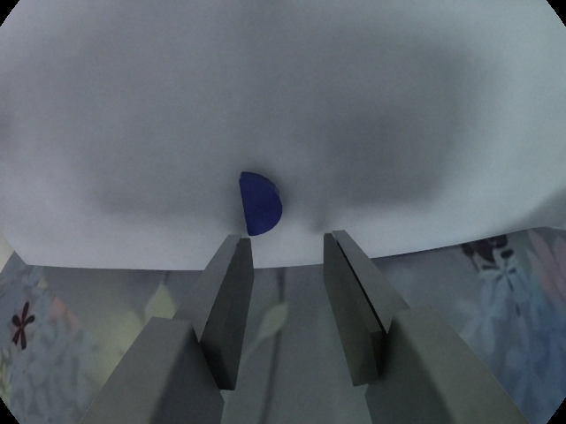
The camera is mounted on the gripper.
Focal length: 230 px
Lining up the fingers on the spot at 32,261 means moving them 0.217m left and 0.039m down.
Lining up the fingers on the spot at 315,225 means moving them 0.011m right and 0.003m up.
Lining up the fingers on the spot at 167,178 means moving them 0.042m left and 0.024m up.
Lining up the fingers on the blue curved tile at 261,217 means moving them 0.009m left and 0.009m up.
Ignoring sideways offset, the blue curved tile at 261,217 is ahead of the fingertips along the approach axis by 0.012m.
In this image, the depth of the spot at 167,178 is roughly 0.074m.
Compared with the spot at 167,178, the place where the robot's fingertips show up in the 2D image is lower.
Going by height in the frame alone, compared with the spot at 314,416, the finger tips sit higher.
